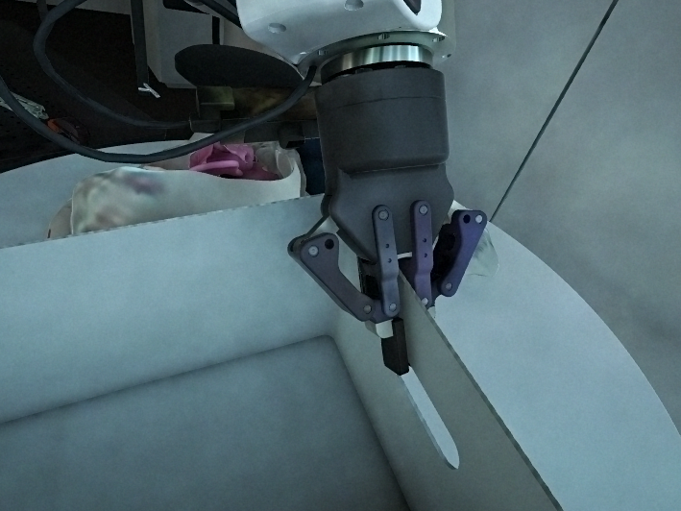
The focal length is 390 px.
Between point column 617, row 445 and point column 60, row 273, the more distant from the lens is point column 617, row 445.
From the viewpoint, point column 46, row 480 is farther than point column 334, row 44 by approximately 10.5cm.
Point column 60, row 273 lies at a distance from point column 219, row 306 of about 11.2cm.
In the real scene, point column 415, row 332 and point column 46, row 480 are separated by 29.3cm, point to point.
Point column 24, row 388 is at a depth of 30.6cm.
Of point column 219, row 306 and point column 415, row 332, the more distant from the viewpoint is point column 219, row 306.
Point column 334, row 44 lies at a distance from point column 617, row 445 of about 54.0cm.
